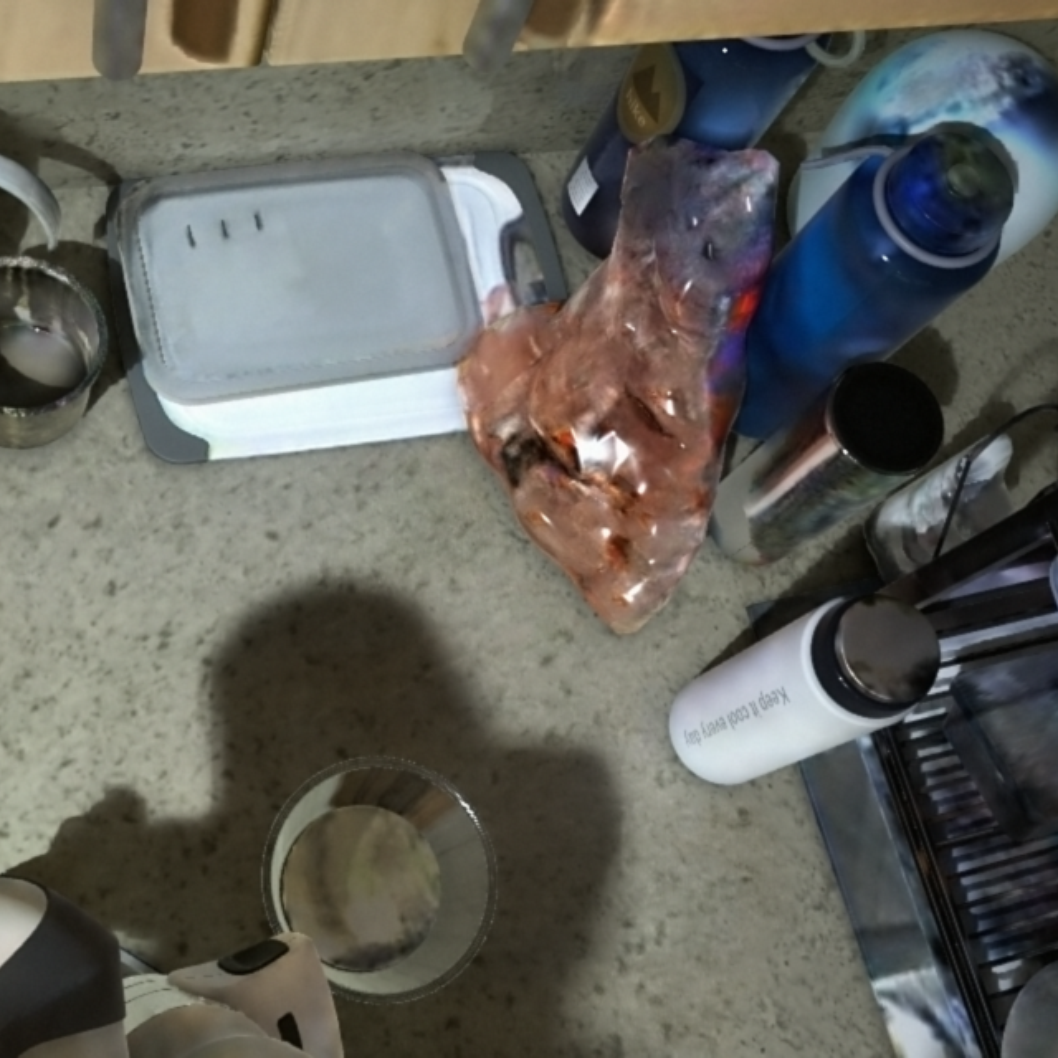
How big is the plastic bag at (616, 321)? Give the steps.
Physical span ≈ 27.3 cm
Edges: (552, 560), (667, 133)
Apparent span = sqrt((667 - 552)^2 + (560 - 133)^2) = 442 px
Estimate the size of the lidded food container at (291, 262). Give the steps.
Physical span ≈ 23.1 cm
Edges: (129, 298), (465, 249)
Apparent span = sqrt((465 - 129)^2 + (298 - 249)^2) = 340 px
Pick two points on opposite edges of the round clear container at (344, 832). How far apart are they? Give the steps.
Physical span ≈ 13.4 cm
Edges: (295, 791), (467, 963)
Apparent span = sqrt((467 - 295)^2 + (963 - 791)^2) = 243 px
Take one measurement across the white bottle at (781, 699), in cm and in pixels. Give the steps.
Physical span ≈ 7.0 cm
Edges: (751, 646), (813, 755)
Apparent span = sqrt((813 - 751)^2 + (755 - 646)^2) = 125 px
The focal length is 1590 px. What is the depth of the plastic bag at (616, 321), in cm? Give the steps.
Depth = focal length * physical span / apparent span = 1590 * 27.3 / 442 = 98.2 cm
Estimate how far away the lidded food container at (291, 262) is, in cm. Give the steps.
Depth = focal length * physical span / apparent span = 1590 * 23.1 / 340 = 108.0 cm
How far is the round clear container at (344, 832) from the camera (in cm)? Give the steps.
Depth = focal length * physical span / apparent span = 1590 * 13.4 / 243 = 87.7 cm
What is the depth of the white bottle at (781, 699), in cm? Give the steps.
Depth = focal length * physical span / apparent span = 1590 * 7.0 / 125 = 89.0 cm
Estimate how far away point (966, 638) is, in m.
1.003
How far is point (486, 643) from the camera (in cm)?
101.7
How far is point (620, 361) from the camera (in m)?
1.002
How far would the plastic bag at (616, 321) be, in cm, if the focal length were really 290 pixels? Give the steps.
Depth = focal length * physical span / apparent span = 290 * 27.3 / 442 = 17.9 cm
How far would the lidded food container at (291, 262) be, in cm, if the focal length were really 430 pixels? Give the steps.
Depth = focal length * physical span / apparent span = 430 * 23.1 / 340 = 29.2 cm
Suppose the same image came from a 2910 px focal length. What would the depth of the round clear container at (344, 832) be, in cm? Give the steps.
Depth = focal length * physical span / apparent span = 2910 * 13.4 / 243 = 160.5 cm
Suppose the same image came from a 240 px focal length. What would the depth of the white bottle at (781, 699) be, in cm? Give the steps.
Depth = focal length * physical span / apparent span = 240 * 7.0 / 125 = 13.4 cm
